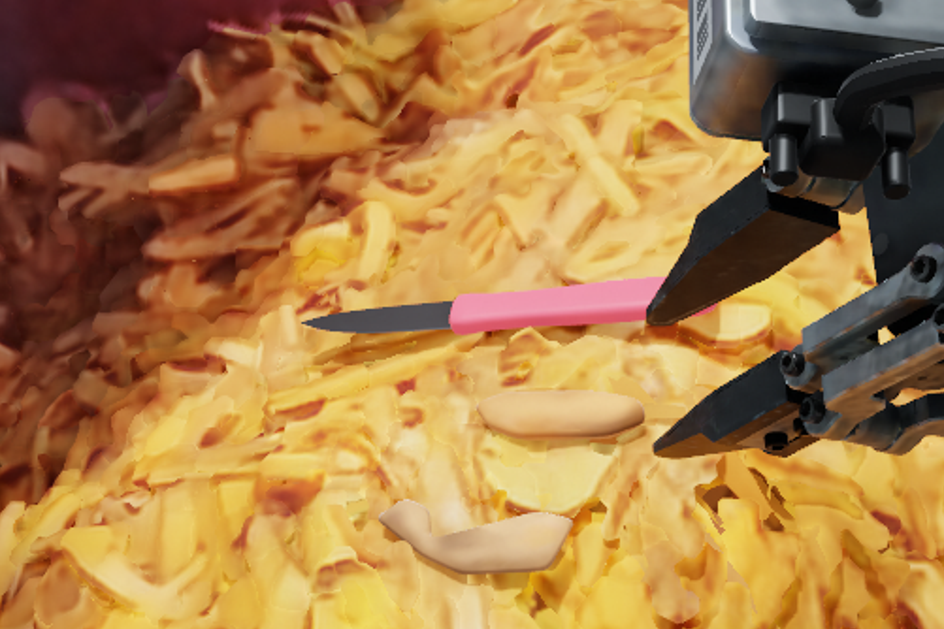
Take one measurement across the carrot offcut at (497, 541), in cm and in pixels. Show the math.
Physical size ≈ 5.5 cm
Edges: (392, 532), (561, 548)
Size in pixels = √((561 - 392)² + (548 - 532)²) = 170 px
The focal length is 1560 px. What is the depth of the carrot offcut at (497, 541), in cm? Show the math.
Depth = focal length × physical size / size in pixels = 1560 × 5.5 / 170 = 50.5 cm
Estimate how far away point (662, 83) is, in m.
0.686
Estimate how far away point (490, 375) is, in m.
0.566
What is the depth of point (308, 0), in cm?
85.2
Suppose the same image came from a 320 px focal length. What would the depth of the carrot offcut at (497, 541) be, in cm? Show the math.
Depth = focal length × physical size / size in pixels = 320 × 5.5 / 170 = 10.4 cm
